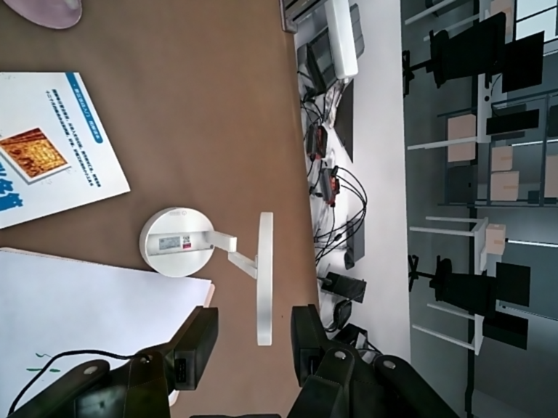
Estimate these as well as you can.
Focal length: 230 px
how far between the power supply @ [321, 70] and the big adapter @ [346, 288]
65.2cm.
Which of these two is further from the camera: the big adapter @ [346, 288], the white rectangular box @ [344, 37]?
The big adapter.
Determine whether the power supply @ [321, 70] is located at a distance greater than 30cm from the camera. Reply YES or NO.
YES.
What is the depth separation between the white foldable desk lamp @ [180, 249] and the spot at pixel [352, 81], the farther of the two?
40.0cm.
